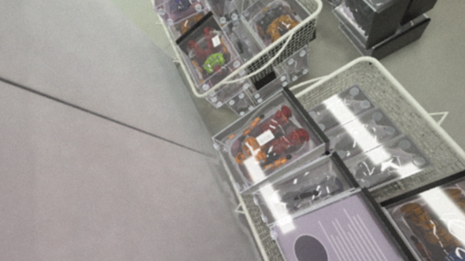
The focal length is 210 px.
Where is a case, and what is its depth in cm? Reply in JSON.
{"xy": [306, 185], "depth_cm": 25.5}
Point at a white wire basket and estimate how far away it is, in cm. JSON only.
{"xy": [301, 24], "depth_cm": 31.9}
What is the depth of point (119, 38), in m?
0.302
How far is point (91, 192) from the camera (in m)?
0.131
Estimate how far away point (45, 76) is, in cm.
15.0
